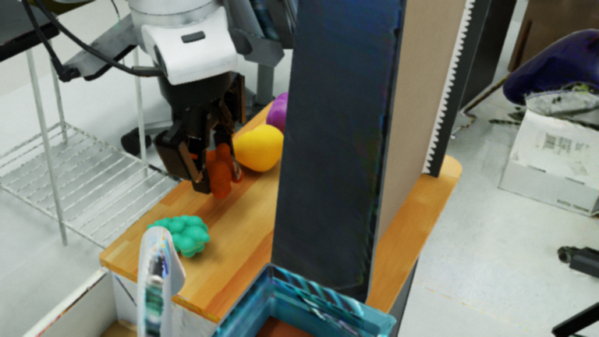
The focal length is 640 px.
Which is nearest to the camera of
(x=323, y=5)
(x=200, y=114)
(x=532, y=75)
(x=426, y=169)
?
(x=323, y=5)

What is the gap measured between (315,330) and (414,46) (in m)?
0.253

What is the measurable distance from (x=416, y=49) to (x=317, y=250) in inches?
7.74

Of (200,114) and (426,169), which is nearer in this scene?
(200,114)

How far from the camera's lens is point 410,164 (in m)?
0.740

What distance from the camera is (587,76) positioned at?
1793mm

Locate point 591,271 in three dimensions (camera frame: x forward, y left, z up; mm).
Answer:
(1515, -690, -244)

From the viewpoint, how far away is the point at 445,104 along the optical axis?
2.541 feet

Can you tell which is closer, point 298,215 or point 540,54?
point 298,215

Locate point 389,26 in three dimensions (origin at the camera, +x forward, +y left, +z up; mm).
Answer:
(385, -54, 86)

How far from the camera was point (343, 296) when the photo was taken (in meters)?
0.441

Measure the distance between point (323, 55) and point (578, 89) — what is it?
1.564 metres

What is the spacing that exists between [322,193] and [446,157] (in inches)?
17.16

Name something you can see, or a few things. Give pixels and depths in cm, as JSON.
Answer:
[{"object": "lumpy orange toy", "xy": [219, 166], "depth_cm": 72.2}]

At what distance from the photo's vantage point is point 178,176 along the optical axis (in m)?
0.682

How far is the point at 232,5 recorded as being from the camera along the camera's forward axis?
129.5 centimetres

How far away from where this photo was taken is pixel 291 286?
17.80 inches

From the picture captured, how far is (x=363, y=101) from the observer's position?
0.422 meters
